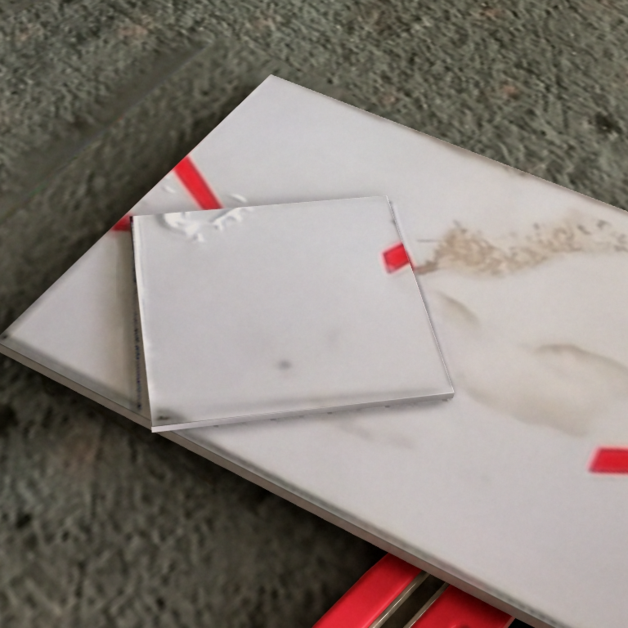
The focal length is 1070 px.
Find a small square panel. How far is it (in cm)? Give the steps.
Position in the image: (235, 303)
Opposite edges: (140, 324), (420, 293)
Apparent size = √((420 - 140)² + (324 - 293)²) = 282 px
Actual size ≈ 9.2 cm
Distance = focal length · actual size / apparent size = 1070 · 9.2 / 282 = 34.9 cm
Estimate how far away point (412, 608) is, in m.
0.296
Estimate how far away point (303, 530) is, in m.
0.318
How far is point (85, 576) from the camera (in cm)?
30.8
